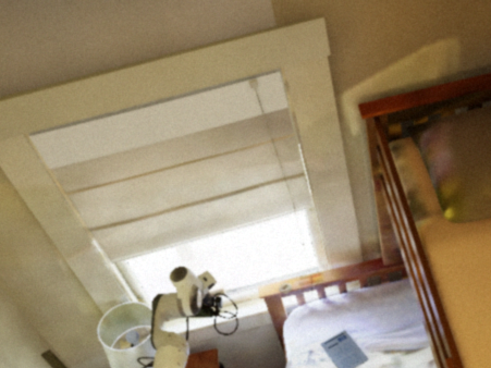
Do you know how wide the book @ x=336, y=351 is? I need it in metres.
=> about 0.13 metres
